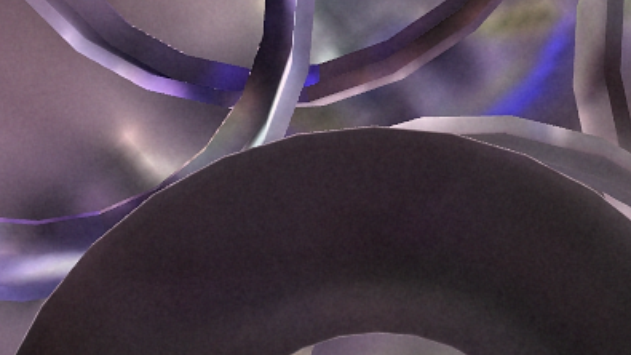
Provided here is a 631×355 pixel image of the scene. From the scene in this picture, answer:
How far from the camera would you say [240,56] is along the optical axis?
118 mm

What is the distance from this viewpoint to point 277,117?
0.092 m

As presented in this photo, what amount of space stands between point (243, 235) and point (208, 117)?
0.052m

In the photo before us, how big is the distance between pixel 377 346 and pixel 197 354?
0.055 meters

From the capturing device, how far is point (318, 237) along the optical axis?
0.068m

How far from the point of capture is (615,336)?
6.7cm

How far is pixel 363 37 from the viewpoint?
117 millimetres

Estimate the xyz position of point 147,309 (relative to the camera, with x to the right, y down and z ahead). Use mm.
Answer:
(-12, 10, 68)

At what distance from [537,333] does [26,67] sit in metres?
0.079

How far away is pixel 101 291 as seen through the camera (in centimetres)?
6.8

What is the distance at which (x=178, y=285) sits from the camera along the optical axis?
68mm

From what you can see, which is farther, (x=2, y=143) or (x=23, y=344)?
(x=2, y=143)

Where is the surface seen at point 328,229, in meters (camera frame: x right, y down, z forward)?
(0.001, 0.004, 0.068)

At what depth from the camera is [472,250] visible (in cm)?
6.8

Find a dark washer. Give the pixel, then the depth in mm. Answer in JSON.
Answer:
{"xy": [144, 293], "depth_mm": 68}
